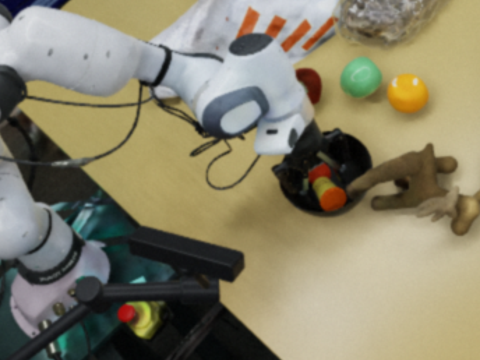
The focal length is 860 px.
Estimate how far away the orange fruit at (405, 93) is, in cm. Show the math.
Actual size ≈ 7.1 cm
Opposite edges: (388, 93), (428, 93)
Size in the image = 428 − 388 = 40 px
Distance from the camera = focal length × actual size / size in the image = 860 × 7.1 / 40 = 152.7 cm
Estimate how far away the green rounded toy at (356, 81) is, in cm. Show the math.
Actual size ≈ 8.0 cm
Opposite edges: (345, 93), (374, 64)
Size in the image = √((374 − 345)² + (93 − 64)²) = 41 px
Distance from the camera = focal length × actual size / size in the image = 860 × 8.0 / 41 = 167.8 cm
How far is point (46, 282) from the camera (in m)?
1.661
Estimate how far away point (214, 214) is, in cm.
166.3
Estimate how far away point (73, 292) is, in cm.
168.2
